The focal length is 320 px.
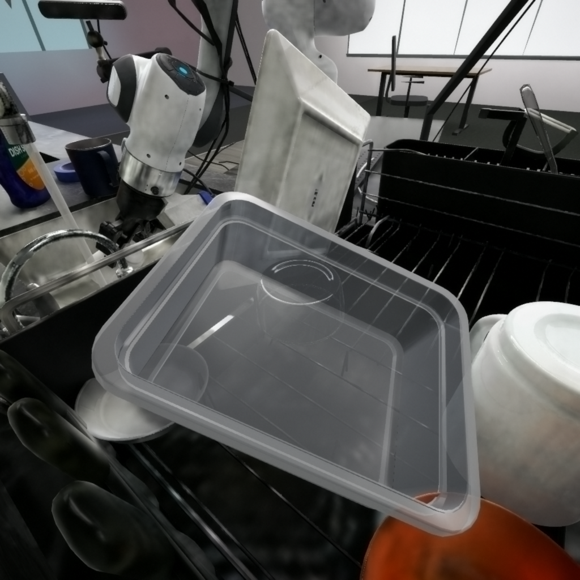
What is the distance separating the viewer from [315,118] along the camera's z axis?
247mm

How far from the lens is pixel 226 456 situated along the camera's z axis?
249mm

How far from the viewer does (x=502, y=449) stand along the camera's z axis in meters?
0.155

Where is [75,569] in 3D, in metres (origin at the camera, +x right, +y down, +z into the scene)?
(-0.140, 0.182, 0.208)

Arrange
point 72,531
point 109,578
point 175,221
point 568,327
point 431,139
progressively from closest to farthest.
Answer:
point 72,531 < point 568,327 < point 109,578 < point 175,221 < point 431,139

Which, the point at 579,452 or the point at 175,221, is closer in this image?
the point at 579,452

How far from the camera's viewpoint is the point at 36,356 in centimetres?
17.0

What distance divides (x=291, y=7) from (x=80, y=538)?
0.918m

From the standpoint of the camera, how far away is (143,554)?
0.094 meters

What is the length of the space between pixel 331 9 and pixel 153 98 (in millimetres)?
509

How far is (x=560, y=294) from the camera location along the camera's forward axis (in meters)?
0.356

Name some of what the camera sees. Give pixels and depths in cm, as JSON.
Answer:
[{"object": "clear plastic container", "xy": [269, 362], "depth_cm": 20.4}, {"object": "dark blue cup", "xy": [98, 165], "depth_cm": 65.8}, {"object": "utensil", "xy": [537, 127], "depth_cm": 31.8}, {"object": "white rectangular dish", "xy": [307, 162], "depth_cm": 26.5}]

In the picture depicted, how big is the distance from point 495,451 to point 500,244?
10.78 inches

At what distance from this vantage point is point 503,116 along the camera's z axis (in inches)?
13.16

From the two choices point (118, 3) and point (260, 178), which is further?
point (118, 3)

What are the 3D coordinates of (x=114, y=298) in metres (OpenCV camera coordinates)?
(-0.107, 0.005, 0.194)

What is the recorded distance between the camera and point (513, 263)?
36.0cm

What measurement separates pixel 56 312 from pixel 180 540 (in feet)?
0.416
